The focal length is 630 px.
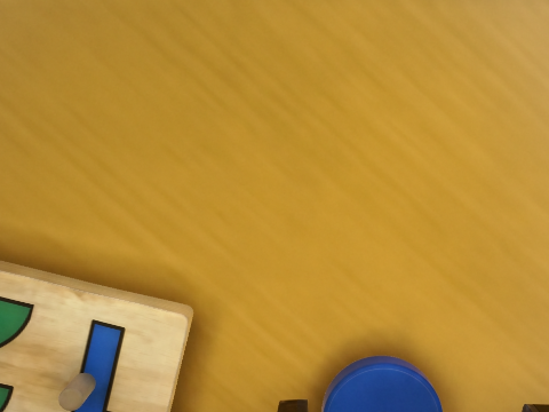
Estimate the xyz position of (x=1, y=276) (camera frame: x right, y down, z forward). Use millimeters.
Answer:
(-79, 20, 189)

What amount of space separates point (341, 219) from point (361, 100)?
0.122ft

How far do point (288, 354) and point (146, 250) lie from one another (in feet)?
0.182

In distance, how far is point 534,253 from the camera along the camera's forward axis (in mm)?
196

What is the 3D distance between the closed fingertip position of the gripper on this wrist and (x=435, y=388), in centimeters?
4.4

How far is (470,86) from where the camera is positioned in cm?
19.1

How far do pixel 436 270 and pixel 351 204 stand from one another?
0.034 metres

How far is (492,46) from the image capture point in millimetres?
189

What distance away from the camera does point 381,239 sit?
197mm

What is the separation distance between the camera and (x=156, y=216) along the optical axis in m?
0.199

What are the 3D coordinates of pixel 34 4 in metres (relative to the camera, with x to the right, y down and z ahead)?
(-0.071, -0.060, 0.193)

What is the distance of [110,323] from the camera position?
0.622ft

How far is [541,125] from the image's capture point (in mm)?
191

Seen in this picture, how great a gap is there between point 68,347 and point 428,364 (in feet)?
0.364

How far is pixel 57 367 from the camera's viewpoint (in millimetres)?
192

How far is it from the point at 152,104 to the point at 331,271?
0.075 metres

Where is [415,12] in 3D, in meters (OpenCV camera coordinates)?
(0.042, -0.058, 0.189)

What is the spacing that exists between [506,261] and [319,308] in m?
0.061

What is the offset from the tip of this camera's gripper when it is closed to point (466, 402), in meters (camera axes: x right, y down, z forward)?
(0.027, 0.006, 0.041)

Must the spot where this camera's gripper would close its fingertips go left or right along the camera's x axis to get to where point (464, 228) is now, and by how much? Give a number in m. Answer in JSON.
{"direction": "right", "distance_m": 0.025}

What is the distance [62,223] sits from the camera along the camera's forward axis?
0.656 feet
